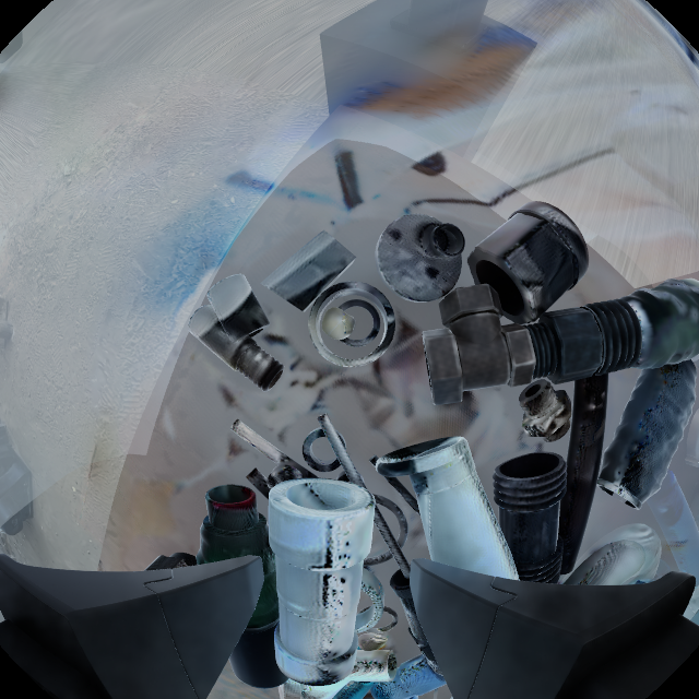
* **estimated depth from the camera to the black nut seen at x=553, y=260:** 10.1 cm
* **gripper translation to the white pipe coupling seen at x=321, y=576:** Left by 0.6 cm, down by 0.9 cm, forward by 0.9 cm
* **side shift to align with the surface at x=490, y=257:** Right by 5.9 cm
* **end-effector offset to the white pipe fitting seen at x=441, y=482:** Right by 3.8 cm, up by 2.4 cm, forward by 2.0 cm
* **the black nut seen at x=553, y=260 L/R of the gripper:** Right
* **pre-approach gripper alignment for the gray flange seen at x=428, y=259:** Right by 3.6 cm, up by 11.0 cm
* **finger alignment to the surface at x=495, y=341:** Right by 5.9 cm, up by 7.6 cm
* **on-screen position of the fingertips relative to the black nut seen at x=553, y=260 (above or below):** Below
